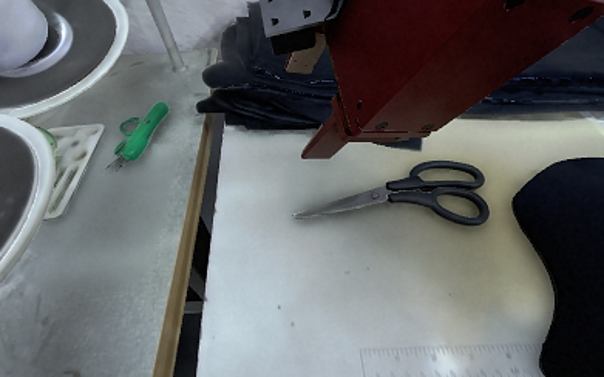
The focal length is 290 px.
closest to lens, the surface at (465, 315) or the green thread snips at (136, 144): The surface at (465, 315).
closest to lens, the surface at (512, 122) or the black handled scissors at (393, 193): The black handled scissors at (393, 193).
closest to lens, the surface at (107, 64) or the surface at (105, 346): The surface at (107, 64).
